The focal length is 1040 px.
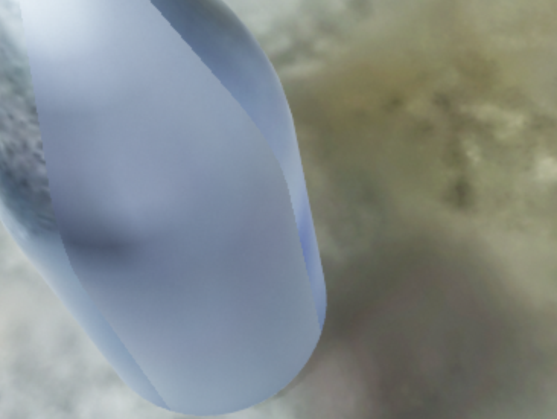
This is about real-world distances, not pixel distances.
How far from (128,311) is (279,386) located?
0.08 m

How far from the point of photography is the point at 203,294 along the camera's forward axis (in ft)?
0.71

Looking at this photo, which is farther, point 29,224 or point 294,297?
point 294,297

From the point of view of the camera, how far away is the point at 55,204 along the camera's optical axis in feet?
0.62

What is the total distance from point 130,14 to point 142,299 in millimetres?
66

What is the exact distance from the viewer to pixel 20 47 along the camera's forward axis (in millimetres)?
169

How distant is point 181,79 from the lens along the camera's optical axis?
17.9 centimetres

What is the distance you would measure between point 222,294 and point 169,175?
0.04 meters

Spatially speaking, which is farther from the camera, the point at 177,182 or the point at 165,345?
the point at 165,345

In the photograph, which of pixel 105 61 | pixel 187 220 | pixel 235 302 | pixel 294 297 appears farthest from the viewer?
pixel 294 297

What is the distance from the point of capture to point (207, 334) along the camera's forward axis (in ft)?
0.77

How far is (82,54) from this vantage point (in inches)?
6.62

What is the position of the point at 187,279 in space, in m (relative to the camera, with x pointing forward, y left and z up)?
(0.207, 0.018, -0.014)

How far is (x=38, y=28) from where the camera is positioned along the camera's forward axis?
165 mm

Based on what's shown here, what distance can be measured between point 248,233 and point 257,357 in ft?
0.19

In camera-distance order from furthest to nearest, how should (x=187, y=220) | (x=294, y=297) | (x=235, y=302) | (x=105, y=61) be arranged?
(x=294, y=297) > (x=235, y=302) > (x=187, y=220) > (x=105, y=61)

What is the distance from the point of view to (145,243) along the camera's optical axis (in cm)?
19.5

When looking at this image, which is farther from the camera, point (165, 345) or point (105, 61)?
point (165, 345)

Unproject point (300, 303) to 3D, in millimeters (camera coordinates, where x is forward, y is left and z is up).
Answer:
(258, -5, -23)

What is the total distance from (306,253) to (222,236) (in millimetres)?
50

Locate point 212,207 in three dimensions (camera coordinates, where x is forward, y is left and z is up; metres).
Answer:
(0.195, 0.012, 0.000)

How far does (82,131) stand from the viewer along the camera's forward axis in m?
0.18
